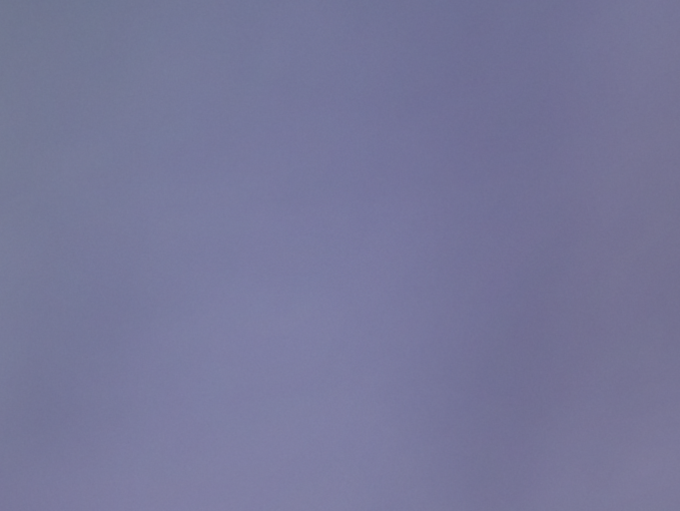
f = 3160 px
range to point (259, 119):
65.7 cm
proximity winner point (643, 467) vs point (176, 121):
point (176, 121)
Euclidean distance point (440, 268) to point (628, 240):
4.3 cm
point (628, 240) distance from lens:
70.7 cm
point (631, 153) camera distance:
68.7 cm
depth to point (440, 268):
70.1 cm
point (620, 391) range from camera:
74.5 cm
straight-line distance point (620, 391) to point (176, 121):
14.8 cm
